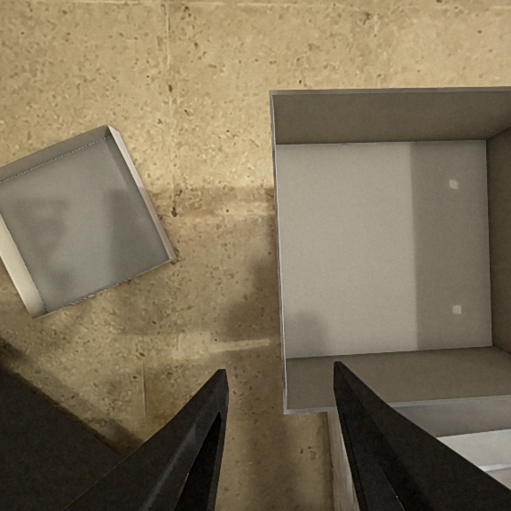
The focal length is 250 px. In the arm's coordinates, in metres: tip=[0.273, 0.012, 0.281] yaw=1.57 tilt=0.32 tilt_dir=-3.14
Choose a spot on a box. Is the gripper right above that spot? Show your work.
Box: at (367, 230)
Going straight down, the gripper lands at: (278, 283)
Gap right in the picture ≈ 0.082 m
Gap up in the picture ≈ 0.065 m
Picture right, in the arm's axes = (cos(yaw), sin(yaw)) = (cos(1.57), sin(1.57)) = (0.001, 1.000)
Picture up, in the arm's axes = (-sin(yaw), cos(yaw)) = (-1.000, 0.001)
Move = gap right · picture right + gap up · picture up = 0.082 · (0.001, 1.000) + 0.065 · (-1.000, 0.001) = (-0.065, 0.082) m
New position = tip + move = (0.273, 0.012) + (-0.065, 0.082) = (0.208, 0.094) m
Distance to move = √((-0.065)² + 0.082²) = 0.105 m
Lined up (within 0.02 m)? 0.105 ≥ 0.02, so no
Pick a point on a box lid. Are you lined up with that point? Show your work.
Box lid: at (117, 231)
Going straight down, the gripper lands at: (278, 283)
Gap right in the picture ≈ -0.229 m
Gap up in the picture ≈ 0.089 m
Picture right, in the arm's axes = (cos(yaw), sin(yaw)) = (cos(1.57), sin(1.57)) = (0.001, 1.000)
Picture up, in the arm's axes = (-sin(yaw), cos(yaw)) = (-1.000, 0.001)
Move = gap right · picture right + gap up · picture up = -0.229 · (0.001, 1.000) + 0.089 · (-1.000, 0.001) = (-0.089, -0.229) m
New position = tip + move = (0.273, 0.012) + (-0.089, -0.229) = (0.184, -0.217) m
Distance to move = √((-0.089)² + (-0.229)²) = 0.246 m
Lined up (within 0.02 m)? 0.246 ≥ 0.02, so no
